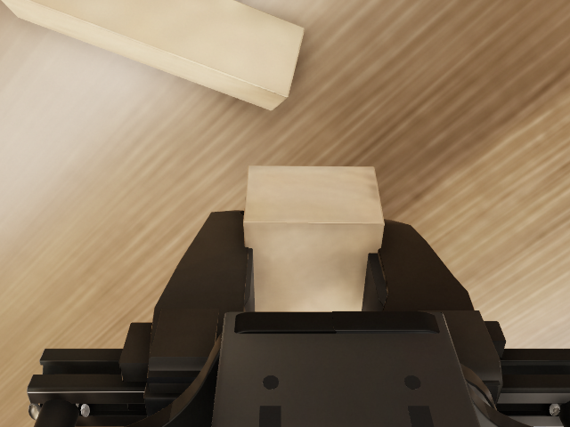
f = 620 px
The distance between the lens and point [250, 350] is 7.1 cm.
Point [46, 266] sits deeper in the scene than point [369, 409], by 15.4 cm.
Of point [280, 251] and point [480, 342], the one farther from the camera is point [280, 251].
